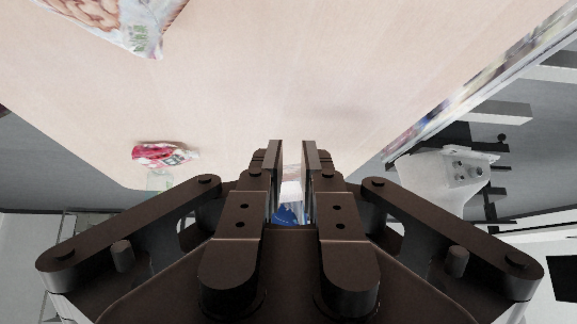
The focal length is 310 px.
The surface at <404, 303> or the red jelly drink pouch at <166, 151>: which one is farther away from the camera?
red jelly drink pouch at <166, 151>

Estimate the camera's range to the surface at <454, 144>. Give it in cm. Number only.
63.6

How far is the red jelly drink pouch at <166, 151> to the surface at <190, 259>? Give it in cm. Number only.
60.6

What's the camera depth reading for the surface at <506, 246>? Give it in cm. Number only.
8.1

Which of the surface at <73, 19> or the surface at <190, 259> is the shorter distance from the camera?
surface at <190, 259>

Does the surface at <357, 246> sit beyond the 4 cm mark from the camera?
Yes

What's the distance from my viewpoint to the surface at <149, 274>? Give it in cm. Number only.
8.5

How long would a straight line from the surface at <454, 144> to the surface at <149, 274> be? Give it in cm. Number only.
67.6

